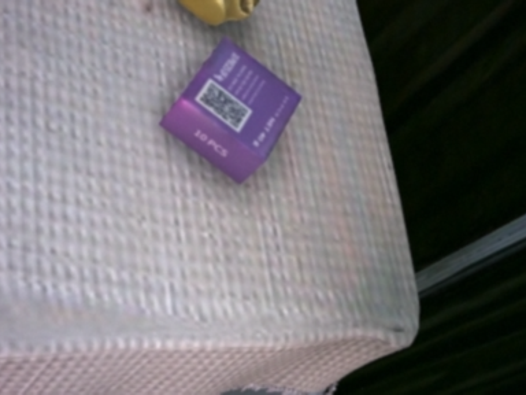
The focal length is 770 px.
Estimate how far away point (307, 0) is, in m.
0.62
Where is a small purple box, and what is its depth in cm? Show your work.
Position in the image: (232, 122)
Edge pixels: (201, 156), (266, 68)
Span in the image = sqrt((266 - 201)^2 + (156 - 68)^2) = 109 px
Actual span ≈ 7.4 cm
Depth = focal length * actual span / span in the image = 770 * 7.4 / 109 = 52.3 cm
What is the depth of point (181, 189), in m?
0.48
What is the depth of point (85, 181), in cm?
45.2
